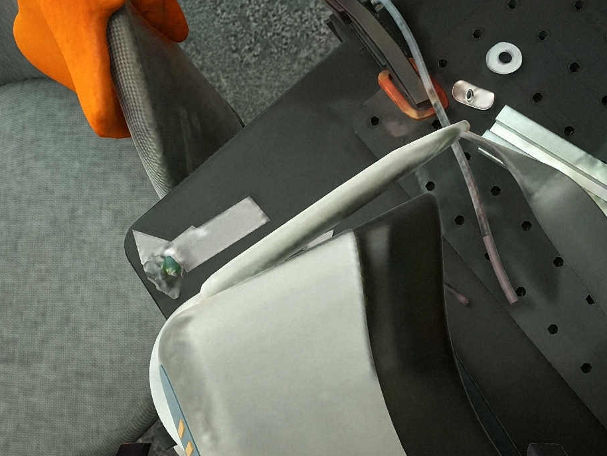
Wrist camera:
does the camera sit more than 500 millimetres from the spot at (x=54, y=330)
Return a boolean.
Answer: true
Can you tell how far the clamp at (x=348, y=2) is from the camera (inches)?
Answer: The clamp at (x=348, y=2) sits about 16.7 inches away.
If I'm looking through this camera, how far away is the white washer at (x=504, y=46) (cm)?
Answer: Looks like 42.5 centimetres.
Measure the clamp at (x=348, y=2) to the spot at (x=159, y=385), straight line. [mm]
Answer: About 235 millimetres, straight-line.
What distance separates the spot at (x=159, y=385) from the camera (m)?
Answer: The depth is 0.321 metres.
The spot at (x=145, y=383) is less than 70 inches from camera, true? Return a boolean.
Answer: true
